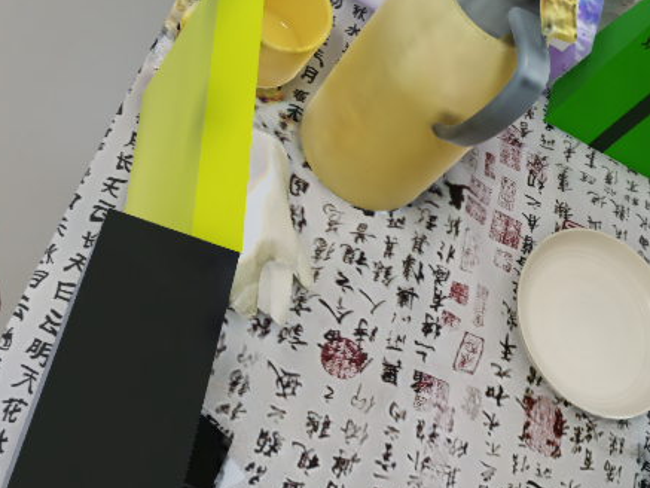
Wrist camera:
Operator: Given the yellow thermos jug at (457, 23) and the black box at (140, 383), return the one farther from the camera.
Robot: It's the yellow thermos jug.
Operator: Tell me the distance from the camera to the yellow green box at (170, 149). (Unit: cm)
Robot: 61.2 centimetres.
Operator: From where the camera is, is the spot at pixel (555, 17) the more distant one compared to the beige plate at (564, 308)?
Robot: nope
